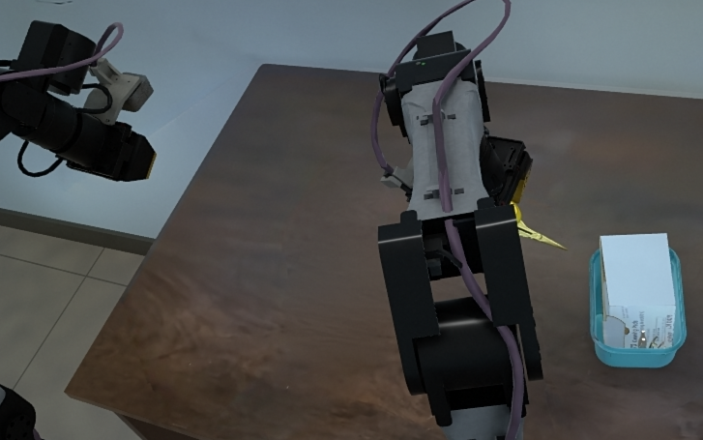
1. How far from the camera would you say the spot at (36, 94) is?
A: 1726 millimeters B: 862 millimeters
B: 862 millimeters
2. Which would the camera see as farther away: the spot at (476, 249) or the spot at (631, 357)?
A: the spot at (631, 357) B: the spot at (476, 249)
A: the spot at (631, 357)
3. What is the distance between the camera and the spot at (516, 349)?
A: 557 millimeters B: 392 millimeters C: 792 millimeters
A: 557 millimeters
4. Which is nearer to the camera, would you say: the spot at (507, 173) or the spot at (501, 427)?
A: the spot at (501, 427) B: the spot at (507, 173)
A: the spot at (501, 427)
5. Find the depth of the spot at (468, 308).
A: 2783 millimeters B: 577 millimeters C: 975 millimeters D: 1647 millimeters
B: 577 millimeters
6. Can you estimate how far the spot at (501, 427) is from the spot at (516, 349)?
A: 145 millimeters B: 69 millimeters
B: 69 millimeters
